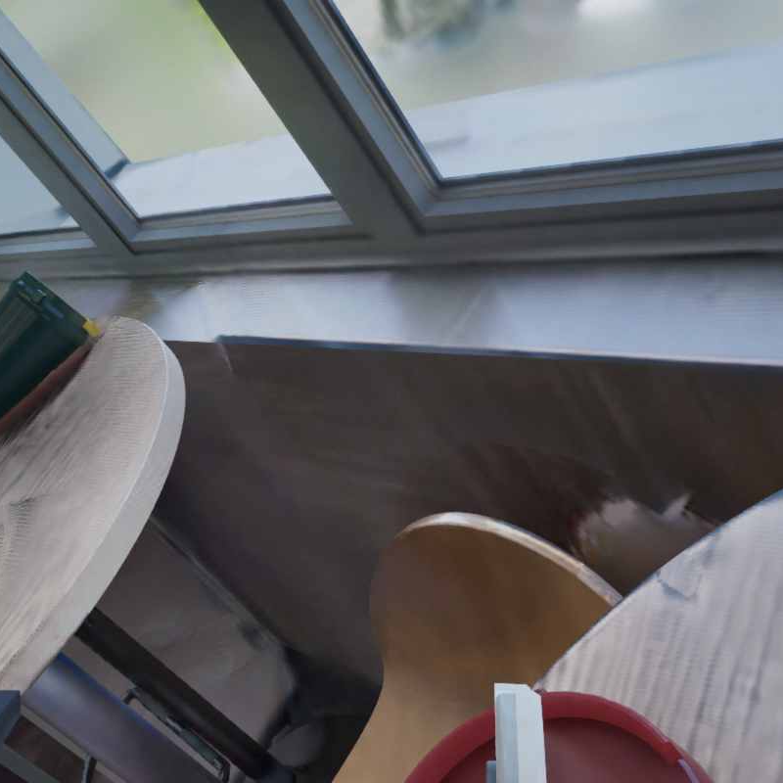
the point at x=483, y=773 distance from fingertips ... 14.5 cm
the point at x=517, y=713 L-R distance from jaws ... 2.3 cm right
lateral correction for the point at x=529, y=715 ... 2.5 cm right
end effector approach distance the point at x=529, y=715 ... 7.7 cm
